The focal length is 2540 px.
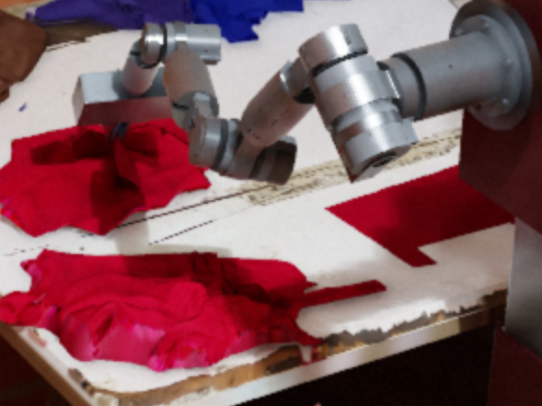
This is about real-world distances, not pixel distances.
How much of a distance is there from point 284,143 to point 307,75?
0.717ft

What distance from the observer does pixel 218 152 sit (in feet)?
10.116

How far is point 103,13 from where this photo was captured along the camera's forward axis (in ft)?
13.325

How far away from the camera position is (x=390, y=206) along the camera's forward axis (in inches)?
141.50

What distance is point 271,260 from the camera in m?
3.444

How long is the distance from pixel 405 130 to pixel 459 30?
16.9 cm

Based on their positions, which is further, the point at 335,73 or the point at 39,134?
the point at 39,134

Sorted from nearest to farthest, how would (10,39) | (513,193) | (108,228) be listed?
1. (513,193)
2. (108,228)
3. (10,39)

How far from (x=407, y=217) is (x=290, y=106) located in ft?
2.173

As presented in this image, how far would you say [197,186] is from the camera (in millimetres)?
3580

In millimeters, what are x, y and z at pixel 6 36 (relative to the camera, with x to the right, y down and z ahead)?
(-415, -262, 3972)

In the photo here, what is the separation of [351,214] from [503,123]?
64.2cm

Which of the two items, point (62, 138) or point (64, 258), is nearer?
point (64, 258)

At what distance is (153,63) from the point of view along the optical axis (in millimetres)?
3335

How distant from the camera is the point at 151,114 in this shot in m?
3.485

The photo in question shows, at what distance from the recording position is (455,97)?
288.5 centimetres

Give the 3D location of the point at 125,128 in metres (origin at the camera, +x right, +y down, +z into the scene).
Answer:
(-0.203, -0.104, 3.549)
